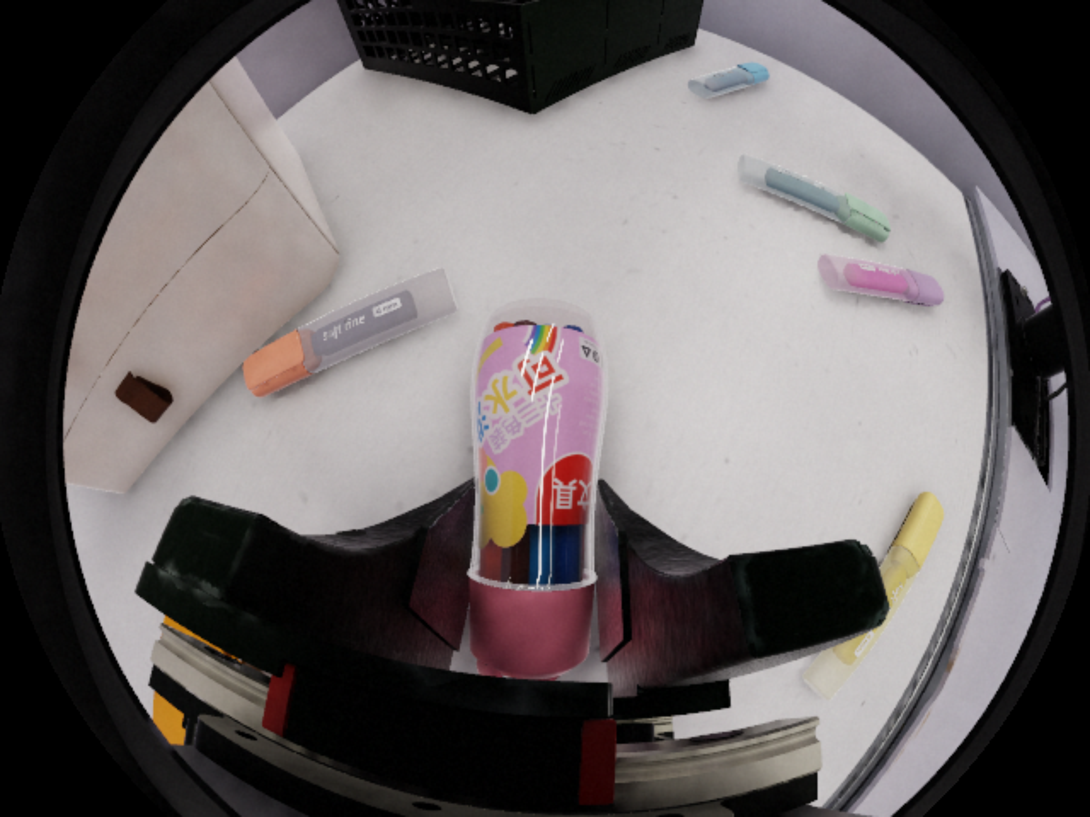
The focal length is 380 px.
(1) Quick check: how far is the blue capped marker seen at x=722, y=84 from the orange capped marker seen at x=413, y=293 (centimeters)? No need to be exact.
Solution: approx 30 centimeters
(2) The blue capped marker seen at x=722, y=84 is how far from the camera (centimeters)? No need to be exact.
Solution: 21 centimeters.
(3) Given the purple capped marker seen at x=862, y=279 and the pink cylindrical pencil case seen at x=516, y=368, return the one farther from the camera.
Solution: The purple capped marker is further away.
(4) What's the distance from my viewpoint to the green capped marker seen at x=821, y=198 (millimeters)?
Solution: Maybe 174 millimeters.
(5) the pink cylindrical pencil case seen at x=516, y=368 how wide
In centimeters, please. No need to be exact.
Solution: Close to 4 centimeters.
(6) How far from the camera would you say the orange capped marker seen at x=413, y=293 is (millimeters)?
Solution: Approximately 162 millimeters.
